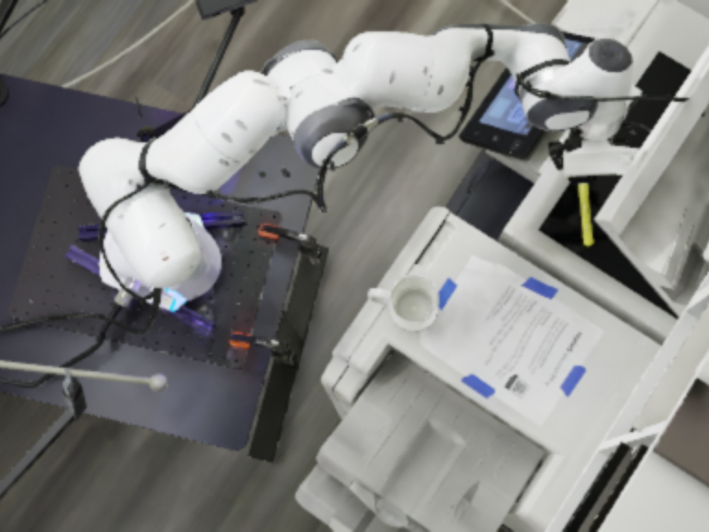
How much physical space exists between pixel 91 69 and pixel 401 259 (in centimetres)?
158.2

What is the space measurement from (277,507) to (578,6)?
1.549 meters

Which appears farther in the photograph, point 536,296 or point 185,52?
point 185,52

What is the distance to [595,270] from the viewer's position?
199.5 cm

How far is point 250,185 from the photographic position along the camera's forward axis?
205.2 cm

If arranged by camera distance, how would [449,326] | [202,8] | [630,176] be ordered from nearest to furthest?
[630,176], [202,8], [449,326]

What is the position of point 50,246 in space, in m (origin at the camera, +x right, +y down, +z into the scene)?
(-0.576, -0.037, 2.032)

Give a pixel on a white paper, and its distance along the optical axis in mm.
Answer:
(516, 364), 1977 mm

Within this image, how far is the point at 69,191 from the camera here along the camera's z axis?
2055 mm

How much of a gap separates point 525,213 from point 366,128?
607 millimetres

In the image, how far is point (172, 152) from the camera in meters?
1.557

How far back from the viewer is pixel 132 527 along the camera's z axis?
2.913 meters

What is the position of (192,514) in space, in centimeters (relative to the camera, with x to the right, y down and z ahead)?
(-44.0, 67.6, 291.5)

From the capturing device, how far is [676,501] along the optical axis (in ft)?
3.717

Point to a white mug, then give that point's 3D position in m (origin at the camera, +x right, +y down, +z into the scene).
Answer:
(408, 296), at (0.101, 0.057, 1.994)

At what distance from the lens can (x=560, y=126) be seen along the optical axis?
5.606 ft

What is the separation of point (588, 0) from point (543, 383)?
2.540 ft

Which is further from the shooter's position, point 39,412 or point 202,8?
point 39,412

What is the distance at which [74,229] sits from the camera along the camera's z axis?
80.19 inches
